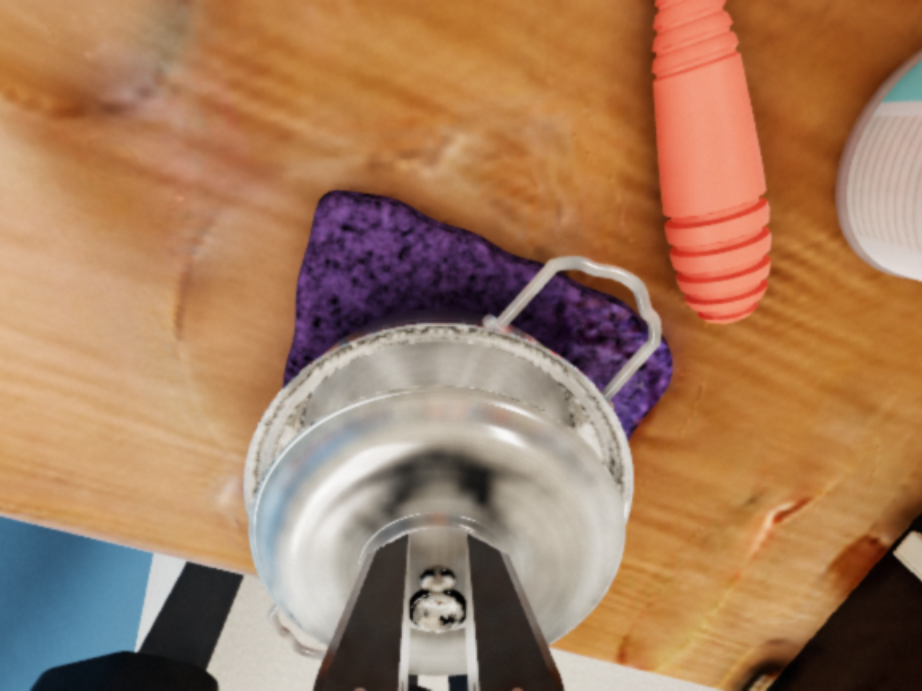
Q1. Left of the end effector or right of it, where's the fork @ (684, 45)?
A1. Hmm, right.

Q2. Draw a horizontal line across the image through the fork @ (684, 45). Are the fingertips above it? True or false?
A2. False.

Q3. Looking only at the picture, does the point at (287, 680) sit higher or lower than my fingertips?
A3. In the picture, the point at (287, 680) appears lower than the fingertips.

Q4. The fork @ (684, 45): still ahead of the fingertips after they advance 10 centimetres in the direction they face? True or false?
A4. False.

